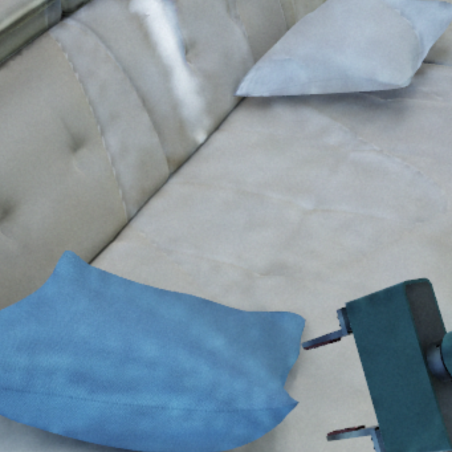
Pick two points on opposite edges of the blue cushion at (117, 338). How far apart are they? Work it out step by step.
Real size ≈ 20.6 cm
Endpoints: (88, 442), (133, 281)
Size in pixels = √((133 − 88)² + (442 − 281)²) = 167 px
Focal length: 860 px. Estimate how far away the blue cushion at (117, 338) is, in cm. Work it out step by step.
Depth = focal length × real size / size in pixels = 860 × 20.6 / 167 = 106.1 cm
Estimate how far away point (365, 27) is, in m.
1.81
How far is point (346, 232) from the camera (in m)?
1.50
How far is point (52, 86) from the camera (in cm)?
150.5
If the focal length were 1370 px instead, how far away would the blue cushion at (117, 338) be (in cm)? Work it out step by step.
Depth = focal length × real size / size in pixels = 1370 × 20.6 / 167 = 169.0 cm
